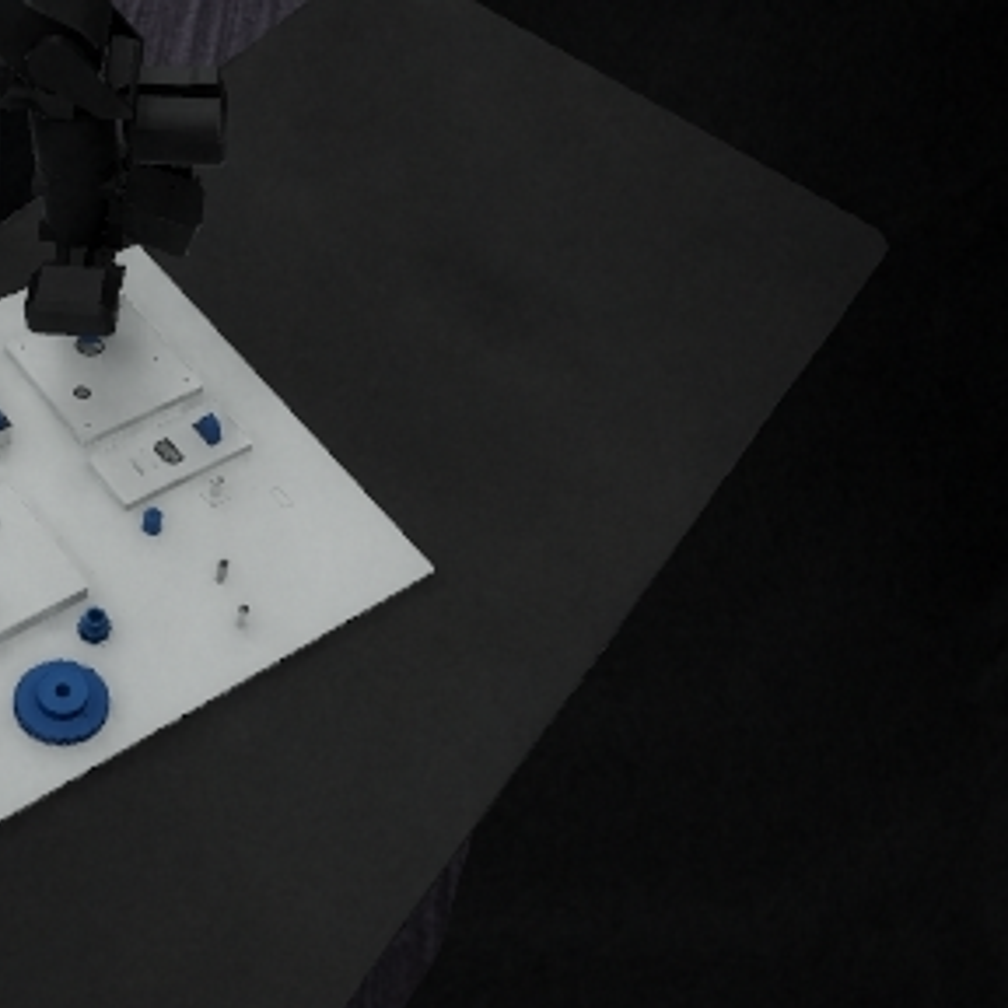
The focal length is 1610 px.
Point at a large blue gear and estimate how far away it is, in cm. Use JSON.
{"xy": [75, 715], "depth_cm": 104.7}
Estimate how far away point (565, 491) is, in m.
1.263
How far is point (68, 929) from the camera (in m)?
0.984
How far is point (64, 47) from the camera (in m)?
0.981
